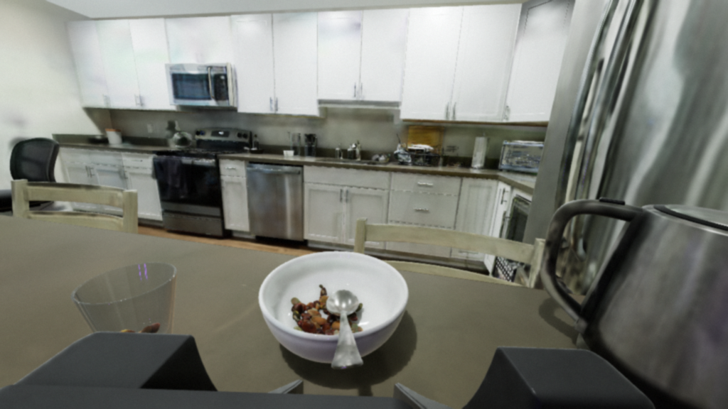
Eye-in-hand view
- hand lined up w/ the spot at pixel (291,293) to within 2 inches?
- no
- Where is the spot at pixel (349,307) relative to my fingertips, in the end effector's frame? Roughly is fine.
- left by 1 centimetre / down by 7 centimetres / forward by 16 centimetres
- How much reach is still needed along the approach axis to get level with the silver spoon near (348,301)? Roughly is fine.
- 17 centimetres
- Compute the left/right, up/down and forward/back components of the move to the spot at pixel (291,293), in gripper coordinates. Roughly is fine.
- left by 8 centimetres / down by 6 centimetres / forward by 18 centimetres
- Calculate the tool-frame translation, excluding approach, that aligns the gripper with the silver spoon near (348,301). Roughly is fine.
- left by 1 centimetre and down by 7 centimetres
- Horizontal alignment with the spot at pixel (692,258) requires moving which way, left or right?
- right
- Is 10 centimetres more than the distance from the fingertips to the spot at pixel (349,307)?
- no
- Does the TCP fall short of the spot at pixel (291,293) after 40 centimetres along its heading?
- no
